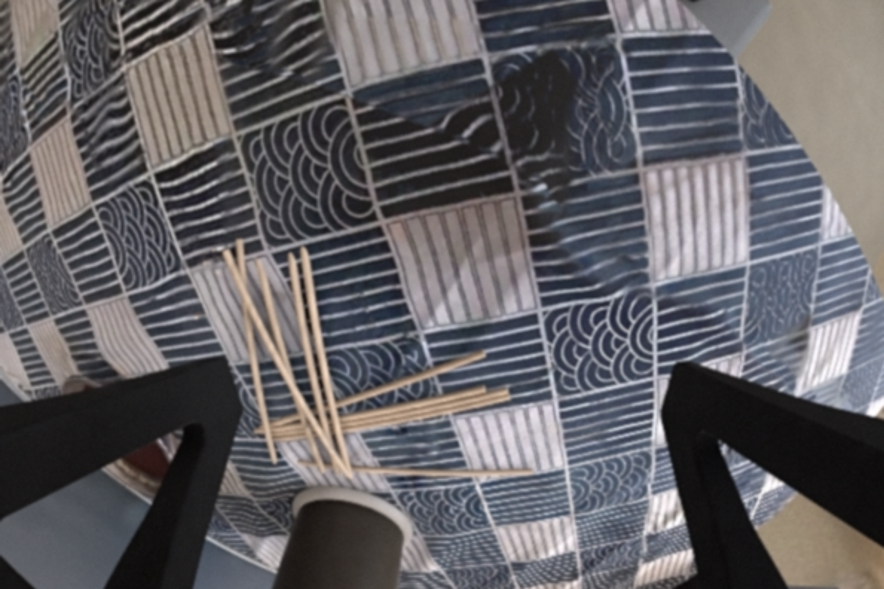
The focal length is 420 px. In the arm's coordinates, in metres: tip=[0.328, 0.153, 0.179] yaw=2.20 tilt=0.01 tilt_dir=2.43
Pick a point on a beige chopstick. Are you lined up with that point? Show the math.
Beige chopstick: pixel (248, 305)
Where the gripper would land: (461, 199)
Error right in the picture ≈ -0.140 m
Error up in the picture ≈ -0.064 m
Picture right, in the arm's axes = (cos(yaw), sin(yaw)) = (cos(2.20), sin(2.20)) = (-0.589, 0.808)
Picture up, in the arm's axes = (-sin(yaw), cos(yaw)) = (-0.808, -0.589)
Move = error right * picture right + error up * picture up = -0.140 * (-0.589, 0.808) + (-0.064) * (-0.808, -0.589) = (0.134, -0.075) m
New position = tip + move = (0.328, 0.153) + (0.134, -0.075) = (0.462, 0.078) m
Length of the move = sqrt(0.134^2 + (-0.075)^2) = 0.154 m
Lined up (within 0.02 m)? 0.154 >= 0.02, so no
